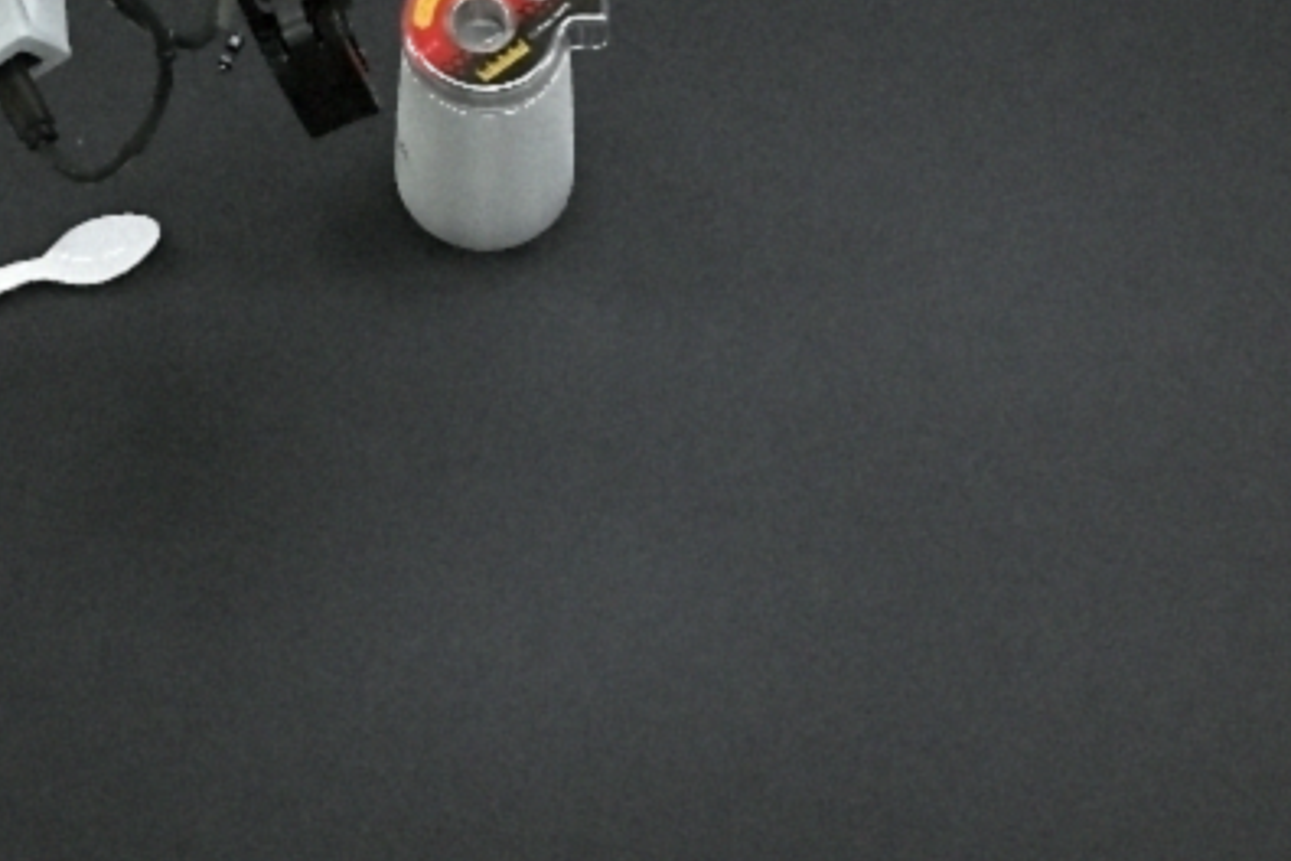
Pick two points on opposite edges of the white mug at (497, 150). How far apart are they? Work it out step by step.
Real size ≈ 8.0 cm
Edges: (395, 149), (573, 152)
Size in pixels = √((573 − 395)² + (152 − 149)²) = 178 px
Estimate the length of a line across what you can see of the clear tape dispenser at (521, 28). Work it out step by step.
Real size ≈ 8.7 cm
Edges: (401, 47), (608, 16)
Size in pixels = √((608 − 401)² + (47 − 16)²) = 209 px
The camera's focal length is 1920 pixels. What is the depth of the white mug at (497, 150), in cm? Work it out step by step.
Distance = focal length × real size ÷ size in pixels = 1920 × 8.0 ÷ 178 = 86.3 cm
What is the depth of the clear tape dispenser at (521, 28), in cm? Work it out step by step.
Distance = focal length × real size ÷ size in pixels = 1920 × 8.7 ÷ 209 = 79.9 cm
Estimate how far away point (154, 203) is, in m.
0.90
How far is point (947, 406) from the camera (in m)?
0.92
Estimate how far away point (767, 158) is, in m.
0.95
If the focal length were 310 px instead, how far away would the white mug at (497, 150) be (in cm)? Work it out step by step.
Distance = focal length × real size ÷ size in pixels = 310 × 8.0 ÷ 178 = 13.9 cm
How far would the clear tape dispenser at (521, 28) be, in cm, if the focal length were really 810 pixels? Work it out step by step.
Distance = focal length × real size ÷ size in pixels = 810 × 8.7 ÷ 209 = 33.7 cm
